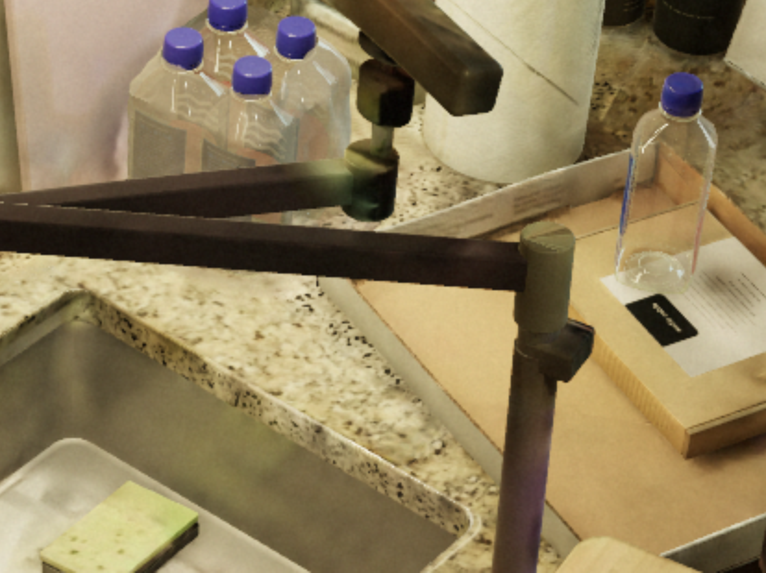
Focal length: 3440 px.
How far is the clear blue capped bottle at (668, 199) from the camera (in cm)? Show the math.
Real span ~ 6.3 cm
Edges: (623, 192), (706, 205)
Span in the image = sqrt((706 - 623)**2 + (205 - 192)**2) = 84 px
Distance = focal length * real span / span in the image = 3440 * 6.3 / 84 = 258.0 cm
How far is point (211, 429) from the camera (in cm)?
262.2
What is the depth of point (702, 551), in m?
2.41
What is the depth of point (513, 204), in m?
2.71
